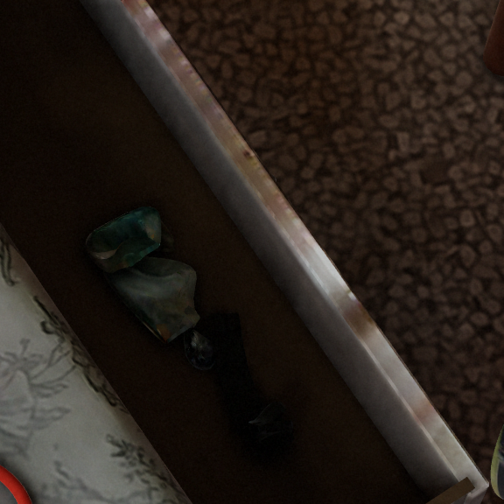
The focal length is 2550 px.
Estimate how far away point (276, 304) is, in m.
2.043
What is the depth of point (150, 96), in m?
2.082
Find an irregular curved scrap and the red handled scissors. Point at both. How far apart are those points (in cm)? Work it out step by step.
Irregular curved scrap: pixel (157, 308), depth ≈ 202.0 cm
Red handled scissors: pixel (13, 480), depth ≈ 176.3 cm
Offset across the image ≈ 15.1 cm
Depth offset = 202.0 - 176.3 = 25.7 cm
Distance = √(offset across the image² + depth offset²) = √(15.1² + 25.7²) = 29.8 cm
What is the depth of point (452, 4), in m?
2.825
